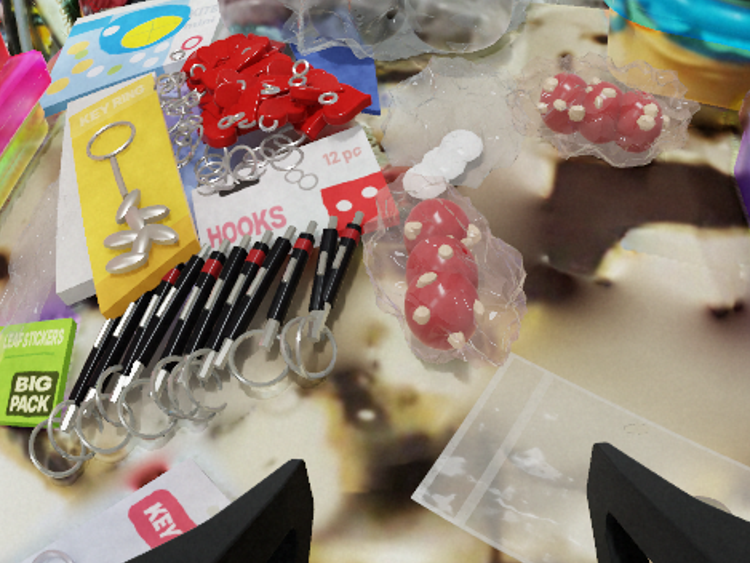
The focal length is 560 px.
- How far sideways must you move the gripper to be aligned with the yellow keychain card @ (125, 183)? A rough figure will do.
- 0.16m left
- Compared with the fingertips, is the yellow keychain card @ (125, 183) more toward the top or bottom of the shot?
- top
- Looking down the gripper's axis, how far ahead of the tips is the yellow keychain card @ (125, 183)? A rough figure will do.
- 0.16m
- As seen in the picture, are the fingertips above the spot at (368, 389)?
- no
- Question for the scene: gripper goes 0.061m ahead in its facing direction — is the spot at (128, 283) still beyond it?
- yes
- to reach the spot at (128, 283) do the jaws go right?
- no
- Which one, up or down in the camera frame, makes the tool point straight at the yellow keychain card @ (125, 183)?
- up
